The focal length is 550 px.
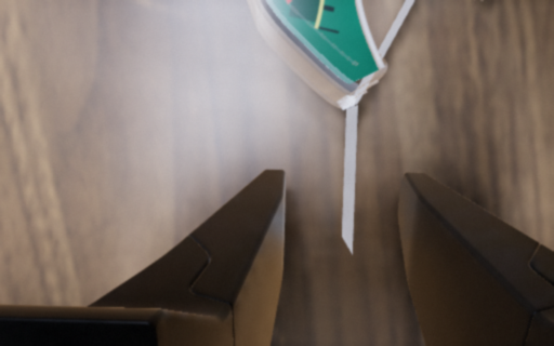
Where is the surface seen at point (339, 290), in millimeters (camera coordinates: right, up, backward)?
(14, -27, -127)

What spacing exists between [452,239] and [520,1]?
70 mm

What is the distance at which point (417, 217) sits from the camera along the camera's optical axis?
0.312 feet

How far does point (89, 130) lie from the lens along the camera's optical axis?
12.5 centimetres

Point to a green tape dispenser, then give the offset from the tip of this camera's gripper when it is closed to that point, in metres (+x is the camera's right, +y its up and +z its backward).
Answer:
(310, 50), offset (-0.007, 0.027, 0.012)

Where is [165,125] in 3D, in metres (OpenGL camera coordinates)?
(-0.025, 0.011, -0.125)

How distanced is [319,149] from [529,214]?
0.050m

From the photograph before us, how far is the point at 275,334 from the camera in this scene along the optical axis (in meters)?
0.128

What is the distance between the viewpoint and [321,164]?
0.410 ft

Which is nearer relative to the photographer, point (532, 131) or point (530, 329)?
point (530, 329)

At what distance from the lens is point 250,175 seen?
0.125 meters

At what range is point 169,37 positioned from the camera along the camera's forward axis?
0.405ft

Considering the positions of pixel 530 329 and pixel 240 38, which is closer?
pixel 530 329

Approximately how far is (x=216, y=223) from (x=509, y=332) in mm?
42

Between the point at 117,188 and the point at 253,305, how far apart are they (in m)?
0.063

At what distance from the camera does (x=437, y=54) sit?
0.403 feet

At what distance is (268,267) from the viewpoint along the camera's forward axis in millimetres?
85
